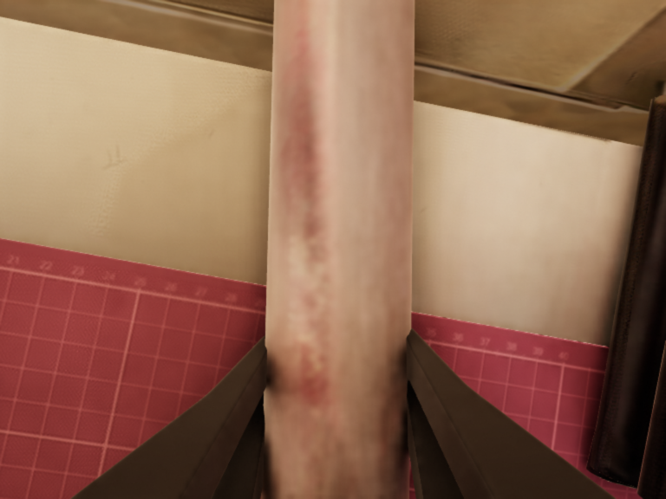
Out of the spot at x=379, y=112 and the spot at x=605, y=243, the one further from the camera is the spot at x=605, y=243.
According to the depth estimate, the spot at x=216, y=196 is 13 centimeters from the camera.
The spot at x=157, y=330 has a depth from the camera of 12 centimeters.
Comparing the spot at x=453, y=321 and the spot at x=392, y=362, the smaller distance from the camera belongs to the spot at x=392, y=362.
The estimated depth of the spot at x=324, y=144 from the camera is 9 centimeters.
